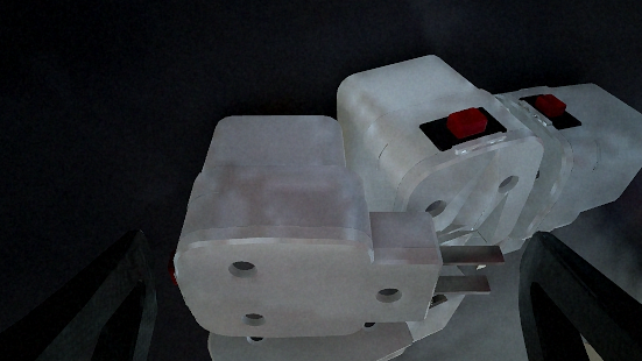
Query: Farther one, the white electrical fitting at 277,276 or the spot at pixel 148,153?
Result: The farther one is the spot at pixel 148,153.
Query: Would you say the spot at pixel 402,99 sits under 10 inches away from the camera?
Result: yes
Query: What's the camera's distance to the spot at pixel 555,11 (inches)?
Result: Approximately 5.9 inches.
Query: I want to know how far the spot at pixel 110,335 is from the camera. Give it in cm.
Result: The depth is 10.5 centimetres.
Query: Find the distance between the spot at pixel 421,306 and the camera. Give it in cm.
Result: 11.0 centimetres.
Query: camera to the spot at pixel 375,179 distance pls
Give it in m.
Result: The depth is 0.120 metres.
